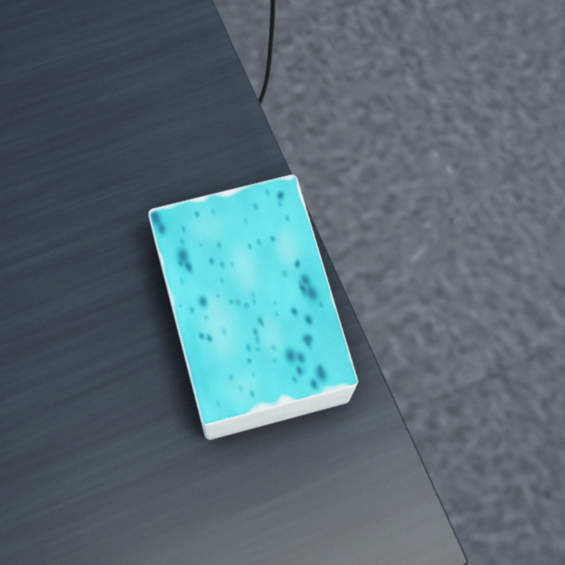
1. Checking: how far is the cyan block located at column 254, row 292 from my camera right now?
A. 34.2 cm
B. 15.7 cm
A
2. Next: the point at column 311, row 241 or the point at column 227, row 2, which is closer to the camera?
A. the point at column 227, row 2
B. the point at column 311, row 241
B
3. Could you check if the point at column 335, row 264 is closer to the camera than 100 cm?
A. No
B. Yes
B
